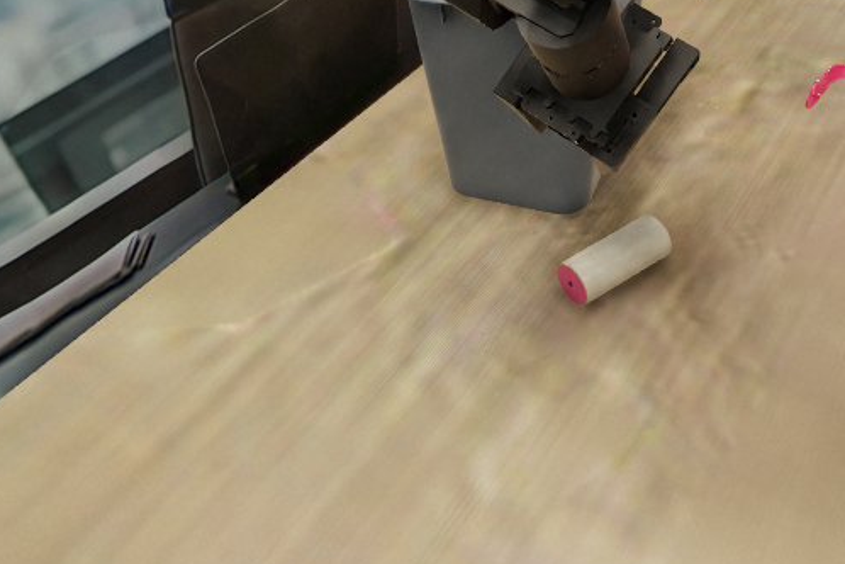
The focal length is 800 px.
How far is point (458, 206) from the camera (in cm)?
83.4
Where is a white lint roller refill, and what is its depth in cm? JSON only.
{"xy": [650, 242], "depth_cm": 71.6}
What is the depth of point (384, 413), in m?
0.672
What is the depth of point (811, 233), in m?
0.749
